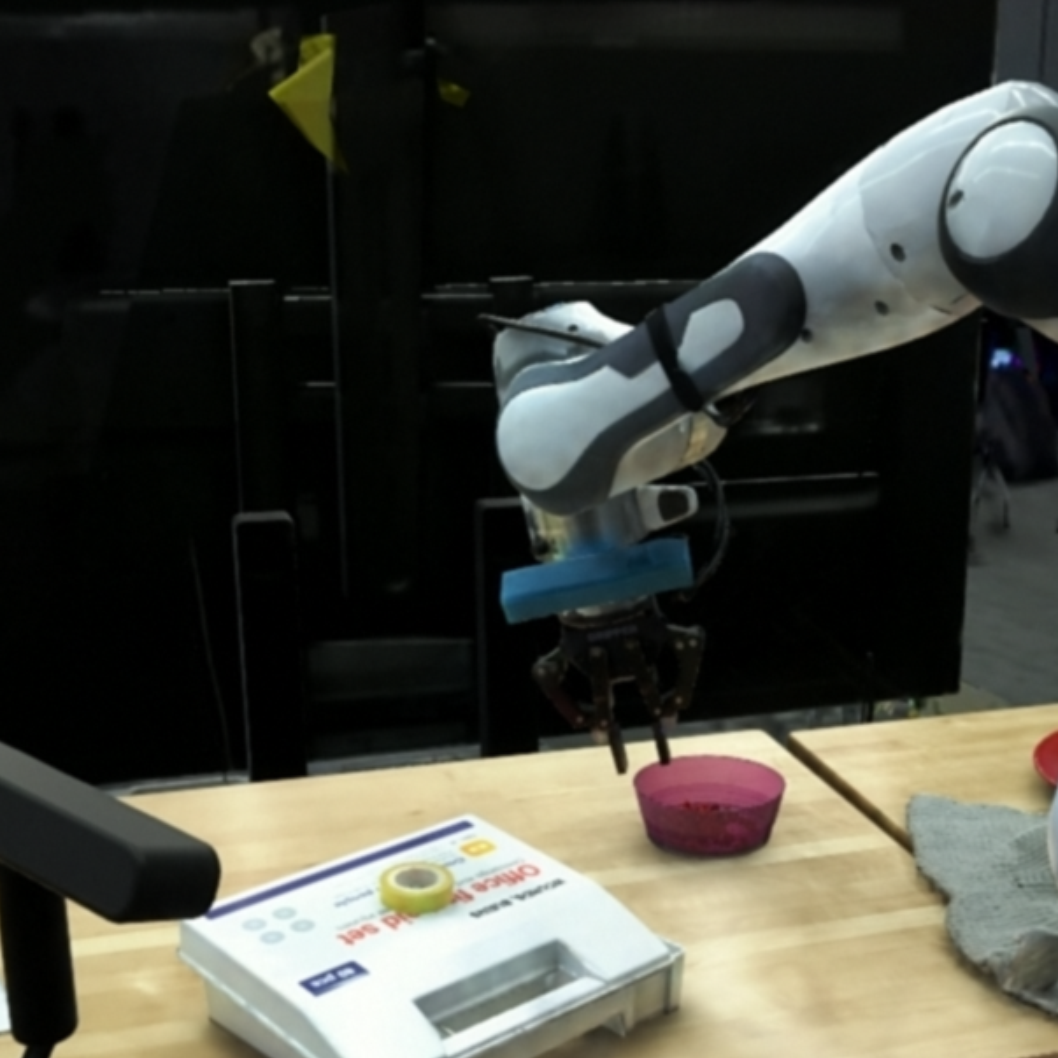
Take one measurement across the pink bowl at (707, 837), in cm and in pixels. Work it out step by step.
True span ≈ 10.7 cm
Edges: (639, 807), (779, 807)
Apparent span = 779 - 639 = 140 px
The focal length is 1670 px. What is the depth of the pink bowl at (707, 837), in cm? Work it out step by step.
Distance = focal length * true span / apparent span = 1670 * 10.7 / 140 = 127.6 cm
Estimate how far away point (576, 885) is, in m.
1.056
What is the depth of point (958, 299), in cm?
96.0
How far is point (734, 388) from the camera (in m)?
1.016
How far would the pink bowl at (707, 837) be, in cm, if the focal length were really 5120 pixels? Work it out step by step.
Distance = focal length * true span / apparent span = 5120 * 10.7 / 140 = 391.3 cm
